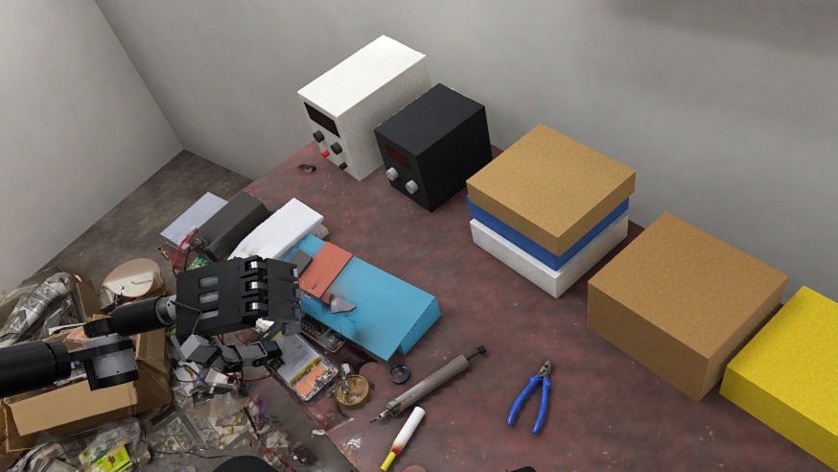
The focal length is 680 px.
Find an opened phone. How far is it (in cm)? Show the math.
Pixel: (298, 373)
Endpoints: (282, 380), (314, 347)
Size in the image = √((314 - 282)² + (380 - 347)²) = 46 px
True size ≈ 7.3 cm
Distance from the camera = focal length × true size / size in the image = 680 × 7.3 / 46 = 107.9 cm
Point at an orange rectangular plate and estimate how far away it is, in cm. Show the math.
Pixel: (326, 267)
Endpoints: (305, 292), (340, 248)
Size in the image = √((340 - 305)² + (292 - 248)²) = 56 px
True size ≈ 9.6 cm
Distance from the camera = focal length × true size / size in the image = 680 × 9.6 / 56 = 116.6 cm
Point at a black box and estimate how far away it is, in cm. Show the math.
Pixel: (445, 137)
Endpoints: (389, 180), (486, 111)
Size in the image = √((486 - 389)² + (180 - 111)²) = 119 px
True size ≈ 20.9 cm
Distance from the camera = focal length × true size / size in the image = 680 × 20.9 / 119 = 119.4 cm
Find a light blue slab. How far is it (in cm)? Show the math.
Pixel: (391, 317)
Endpoints: (349, 339), (388, 273)
Size in the image = √((388 - 349)² + (339 - 273)²) = 77 px
True size ≈ 12.6 cm
Distance from the camera = focal length × true size / size in the image = 680 × 12.6 / 77 = 111.3 cm
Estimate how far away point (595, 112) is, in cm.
130.6
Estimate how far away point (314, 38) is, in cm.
169.3
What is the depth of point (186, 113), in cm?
253.4
